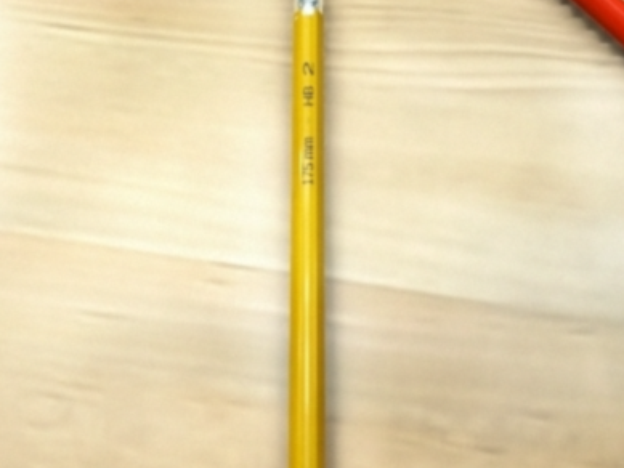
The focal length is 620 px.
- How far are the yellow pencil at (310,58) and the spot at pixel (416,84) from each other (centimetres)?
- 2.9 centimetres
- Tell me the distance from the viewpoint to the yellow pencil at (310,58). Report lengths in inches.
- 6.1 inches
